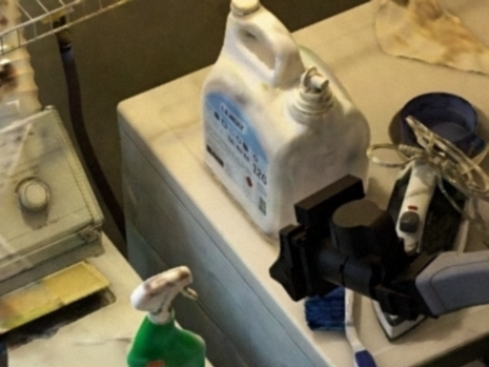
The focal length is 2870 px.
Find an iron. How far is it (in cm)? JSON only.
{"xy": [437, 211], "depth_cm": 380.8}
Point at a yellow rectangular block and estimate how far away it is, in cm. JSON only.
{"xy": [4, 311], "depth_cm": 391.9}
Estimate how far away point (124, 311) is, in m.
3.925
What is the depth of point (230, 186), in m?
3.945
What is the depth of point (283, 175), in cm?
379.7
